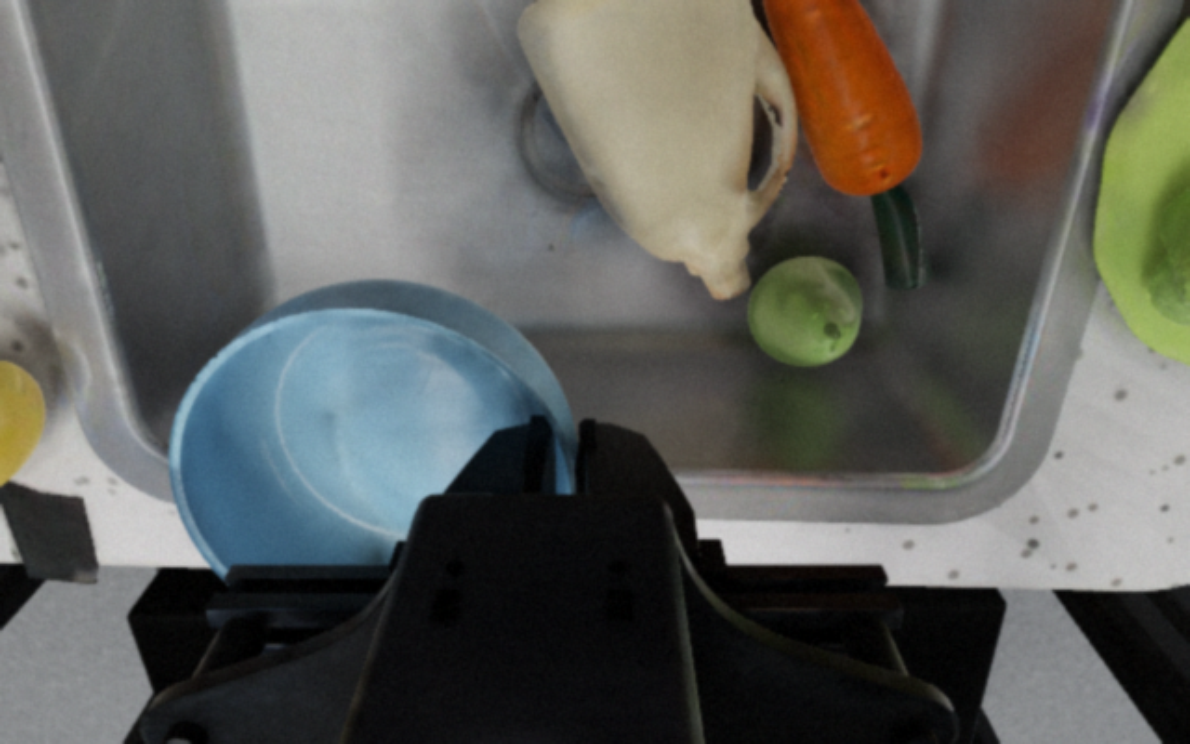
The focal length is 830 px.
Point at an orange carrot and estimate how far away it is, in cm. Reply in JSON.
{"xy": [839, 105], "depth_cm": 21.9}
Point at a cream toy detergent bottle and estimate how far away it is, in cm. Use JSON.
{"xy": [687, 116], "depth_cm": 21.6}
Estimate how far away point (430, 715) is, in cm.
6.5
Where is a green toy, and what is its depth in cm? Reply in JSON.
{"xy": [824, 292], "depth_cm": 23.5}
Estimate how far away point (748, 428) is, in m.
0.240
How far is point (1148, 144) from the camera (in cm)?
17.9
